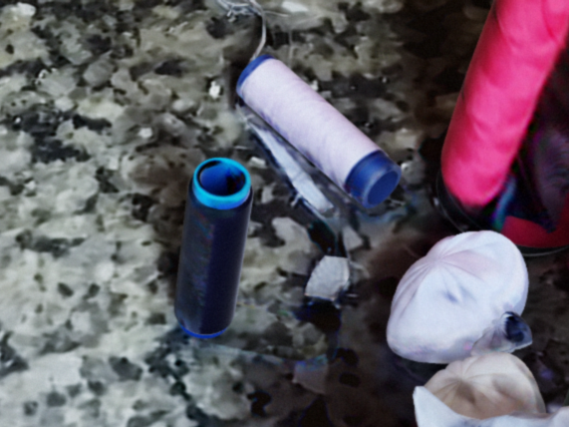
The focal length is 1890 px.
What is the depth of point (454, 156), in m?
0.54
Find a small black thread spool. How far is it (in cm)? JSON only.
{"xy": [217, 237], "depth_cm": 48.3}
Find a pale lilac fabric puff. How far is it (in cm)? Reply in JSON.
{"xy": [466, 289], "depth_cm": 50.2}
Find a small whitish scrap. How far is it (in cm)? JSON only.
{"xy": [321, 278], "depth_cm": 53.3}
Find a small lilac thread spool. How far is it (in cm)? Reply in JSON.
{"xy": [322, 138], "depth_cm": 55.1}
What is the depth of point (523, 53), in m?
0.50
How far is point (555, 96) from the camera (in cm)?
50.3
